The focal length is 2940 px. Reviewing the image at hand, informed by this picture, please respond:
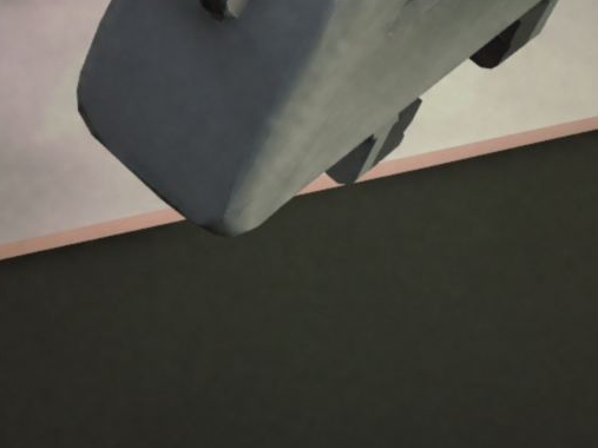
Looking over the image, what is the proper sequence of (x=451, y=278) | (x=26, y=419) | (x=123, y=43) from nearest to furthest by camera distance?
(x=123, y=43) < (x=26, y=419) < (x=451, y=278)

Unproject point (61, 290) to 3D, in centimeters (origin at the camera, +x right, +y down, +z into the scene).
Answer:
(-4.7, 1.3, 58.1)

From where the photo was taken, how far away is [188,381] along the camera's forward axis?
0.577m

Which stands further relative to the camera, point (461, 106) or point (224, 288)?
point (461, 106)

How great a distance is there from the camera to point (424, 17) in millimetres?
468

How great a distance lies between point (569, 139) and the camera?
0.644m

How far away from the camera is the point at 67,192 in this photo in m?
0.587

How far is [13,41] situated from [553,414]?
0.442 feet

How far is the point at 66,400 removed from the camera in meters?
0.566

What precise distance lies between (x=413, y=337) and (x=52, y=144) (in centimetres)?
8.3

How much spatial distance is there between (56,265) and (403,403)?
0.075 m

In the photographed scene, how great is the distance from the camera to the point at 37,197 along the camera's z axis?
58.4 cm

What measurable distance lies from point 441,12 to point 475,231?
0.151m

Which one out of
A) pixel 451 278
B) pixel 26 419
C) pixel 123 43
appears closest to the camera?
pixel 123 43

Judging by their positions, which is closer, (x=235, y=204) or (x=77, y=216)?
(x=235, y=204)

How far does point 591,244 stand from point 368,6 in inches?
7.89

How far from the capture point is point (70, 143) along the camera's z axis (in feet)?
1.952

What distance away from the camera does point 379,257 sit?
1.997 ft

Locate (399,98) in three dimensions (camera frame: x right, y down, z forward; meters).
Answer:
(0.017, -0.021, 0.491)

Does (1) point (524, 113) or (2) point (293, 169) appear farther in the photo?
(1) point (524, 113)

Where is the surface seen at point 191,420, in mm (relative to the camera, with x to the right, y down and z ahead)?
(-21, 38, 571)

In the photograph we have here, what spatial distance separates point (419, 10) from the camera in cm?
46.6

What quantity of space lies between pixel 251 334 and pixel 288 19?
0.529ft
